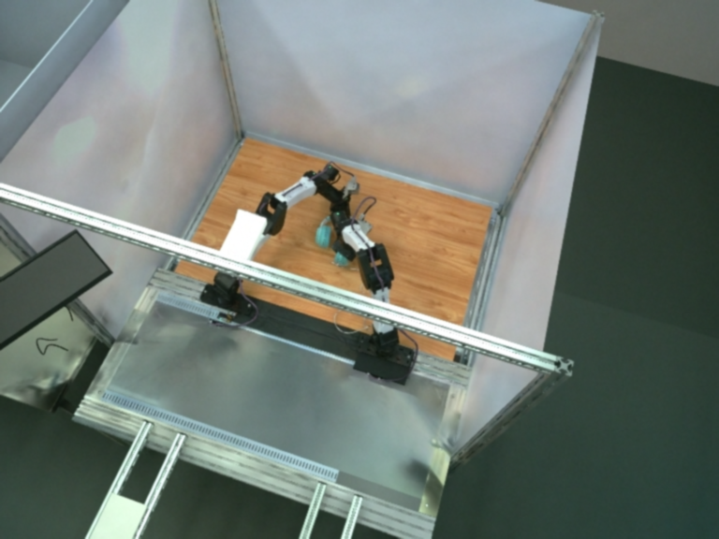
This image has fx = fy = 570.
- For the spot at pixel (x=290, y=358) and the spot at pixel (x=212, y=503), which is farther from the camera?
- The spot at pixel (x=212, y=503)
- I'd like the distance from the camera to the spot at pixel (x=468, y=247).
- 2.3 meters
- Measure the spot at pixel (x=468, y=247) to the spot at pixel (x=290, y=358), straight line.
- 0.8 meters
